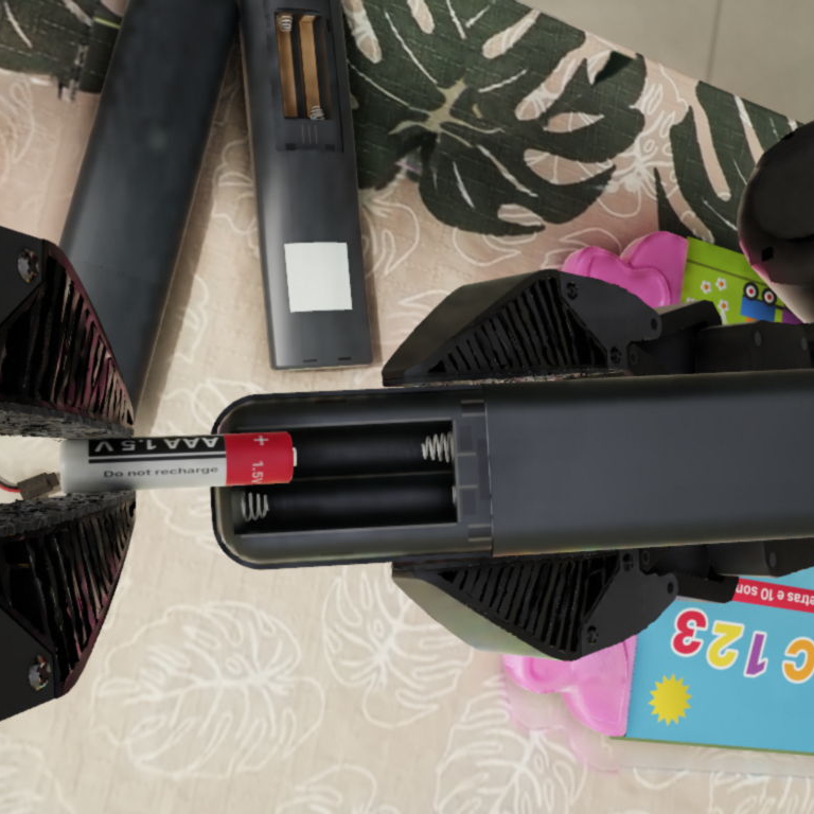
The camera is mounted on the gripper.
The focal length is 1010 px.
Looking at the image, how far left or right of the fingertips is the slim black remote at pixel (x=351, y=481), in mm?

right: 40

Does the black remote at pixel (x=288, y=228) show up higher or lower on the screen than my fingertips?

Higher.

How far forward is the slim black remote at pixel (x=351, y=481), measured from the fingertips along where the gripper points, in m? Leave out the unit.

0.034

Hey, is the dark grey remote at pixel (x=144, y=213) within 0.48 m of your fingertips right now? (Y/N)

Y.

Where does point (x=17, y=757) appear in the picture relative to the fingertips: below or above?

Below.

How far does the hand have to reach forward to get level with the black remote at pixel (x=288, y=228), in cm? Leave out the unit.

24.2

